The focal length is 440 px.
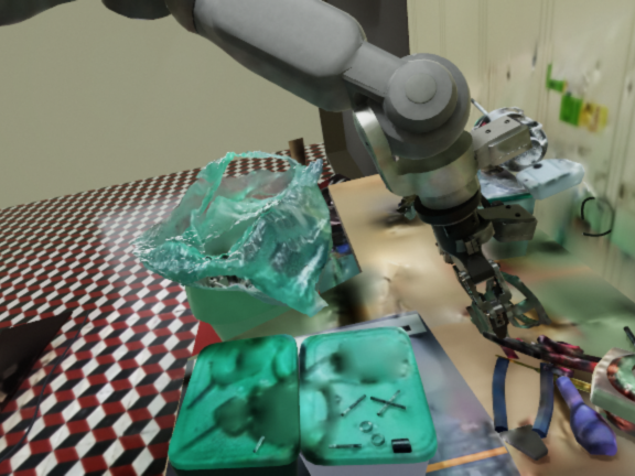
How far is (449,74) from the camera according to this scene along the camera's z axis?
1.233 ft

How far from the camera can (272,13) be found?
403 mm

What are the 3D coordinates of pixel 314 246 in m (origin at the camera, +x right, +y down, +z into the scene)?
(-0.005, 0.013, 0.681)

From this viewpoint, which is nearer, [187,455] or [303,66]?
[303,66]

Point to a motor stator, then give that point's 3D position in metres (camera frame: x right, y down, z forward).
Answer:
(619, 388), at (0.297, 0.149, 0.446)

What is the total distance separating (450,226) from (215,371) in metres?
0.322

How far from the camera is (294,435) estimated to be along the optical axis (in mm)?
436

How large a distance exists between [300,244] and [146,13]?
1.169ft

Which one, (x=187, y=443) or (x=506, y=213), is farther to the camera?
(x=506, y=213)

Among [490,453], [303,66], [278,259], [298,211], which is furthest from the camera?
[298,211]

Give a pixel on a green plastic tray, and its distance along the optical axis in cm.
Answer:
(330, 421), 45.2 cm

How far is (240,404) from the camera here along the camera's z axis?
477 mm

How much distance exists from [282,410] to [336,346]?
4.42 inches

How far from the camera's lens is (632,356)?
0.468 meters

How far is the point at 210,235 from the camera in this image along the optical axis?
30.72 inches

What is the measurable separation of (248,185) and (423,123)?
0.517m

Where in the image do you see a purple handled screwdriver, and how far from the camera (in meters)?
(593, 431), 0.446 meters

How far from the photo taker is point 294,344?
1.795 ft

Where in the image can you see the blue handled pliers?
[518,436]

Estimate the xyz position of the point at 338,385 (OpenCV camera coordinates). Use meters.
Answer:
(0.024, 0.165, 0.492)

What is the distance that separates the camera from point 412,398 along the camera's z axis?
0.465 m
